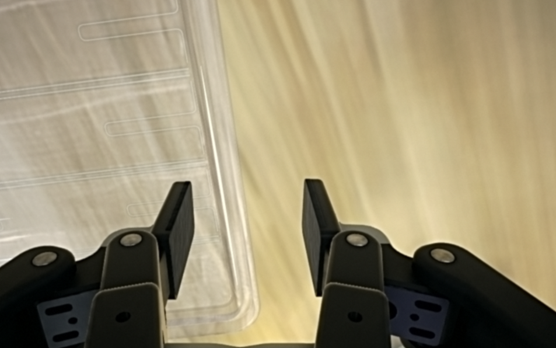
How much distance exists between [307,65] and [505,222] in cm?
16.9

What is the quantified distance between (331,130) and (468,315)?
149 mm

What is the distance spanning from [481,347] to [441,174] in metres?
0.171

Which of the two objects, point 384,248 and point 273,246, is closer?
point 384,248

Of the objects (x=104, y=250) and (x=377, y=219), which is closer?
(x=104, y=250)

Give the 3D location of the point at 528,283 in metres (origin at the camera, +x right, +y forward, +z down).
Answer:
(0.177, 0.282, 0.077)

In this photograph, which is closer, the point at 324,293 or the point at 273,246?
the point at 324,293

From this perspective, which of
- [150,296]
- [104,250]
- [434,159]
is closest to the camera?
[150,296]

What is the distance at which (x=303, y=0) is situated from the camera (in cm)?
20.1

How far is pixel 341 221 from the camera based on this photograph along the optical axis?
253 mm

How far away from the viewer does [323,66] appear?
0.214m

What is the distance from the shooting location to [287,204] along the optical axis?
24.6 centimetres

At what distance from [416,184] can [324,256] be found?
0.162 metres

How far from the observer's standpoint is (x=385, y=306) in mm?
69

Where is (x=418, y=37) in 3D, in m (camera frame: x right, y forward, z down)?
(0.076, 0.212, -0.075)

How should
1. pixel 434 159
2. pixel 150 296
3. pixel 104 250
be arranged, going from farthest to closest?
pixel 434 159
pixel 104 250
pixel 150 296

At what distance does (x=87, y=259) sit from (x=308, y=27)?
164 mm

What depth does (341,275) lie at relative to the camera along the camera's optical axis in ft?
0.268

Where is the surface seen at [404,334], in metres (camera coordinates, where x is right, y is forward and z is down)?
(0.030, 0.093, 0.038)

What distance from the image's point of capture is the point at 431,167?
0.242 meters

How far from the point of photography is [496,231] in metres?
0.263

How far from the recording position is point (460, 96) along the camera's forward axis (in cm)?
22.6

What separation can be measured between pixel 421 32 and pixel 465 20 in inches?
0.94
